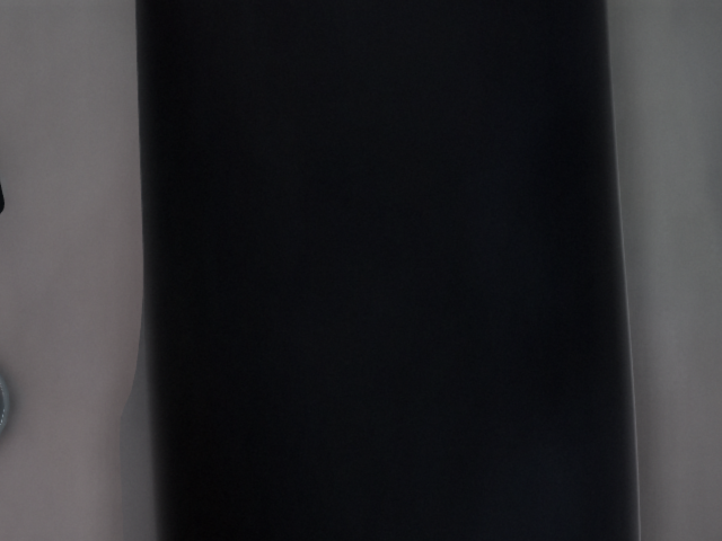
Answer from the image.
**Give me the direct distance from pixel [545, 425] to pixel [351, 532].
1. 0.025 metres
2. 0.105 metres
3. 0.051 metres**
1

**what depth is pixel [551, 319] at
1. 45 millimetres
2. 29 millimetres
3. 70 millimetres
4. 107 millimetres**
4

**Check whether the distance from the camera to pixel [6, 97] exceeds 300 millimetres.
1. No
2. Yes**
1

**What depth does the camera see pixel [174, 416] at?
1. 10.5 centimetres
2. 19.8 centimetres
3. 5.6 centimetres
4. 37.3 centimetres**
1

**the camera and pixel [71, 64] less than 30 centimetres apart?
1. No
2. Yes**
2

